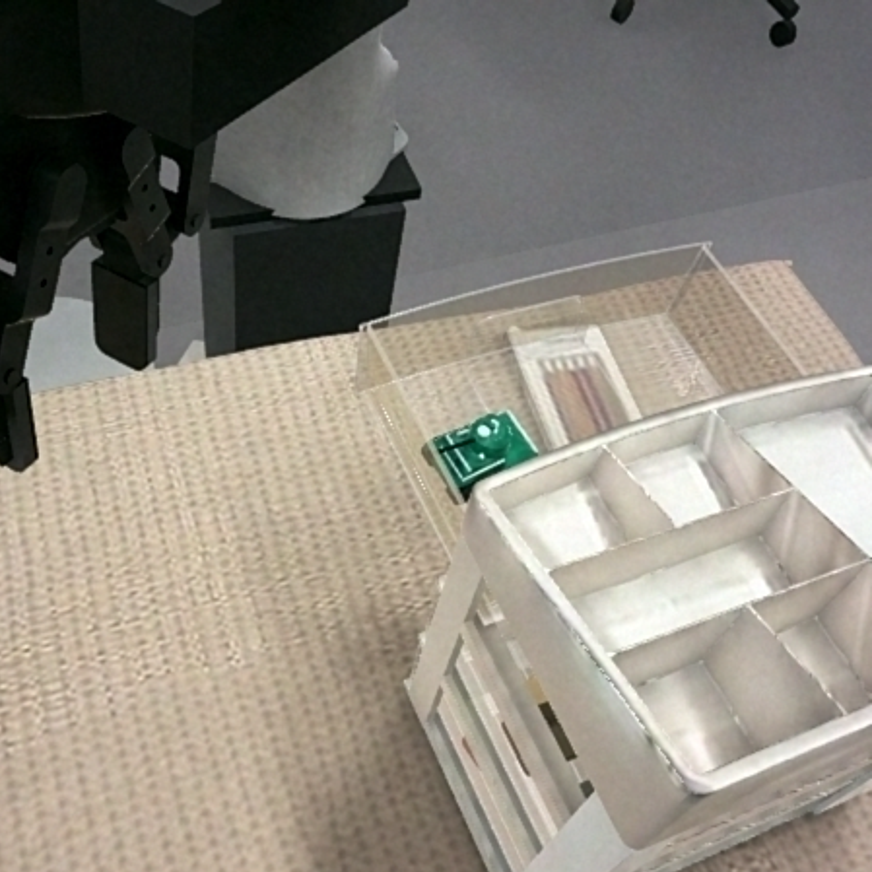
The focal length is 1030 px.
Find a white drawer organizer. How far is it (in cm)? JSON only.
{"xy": [750, 678], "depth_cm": 37.5}
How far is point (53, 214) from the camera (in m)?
0.260
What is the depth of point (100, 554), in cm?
61.4
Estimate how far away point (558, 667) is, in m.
0.375
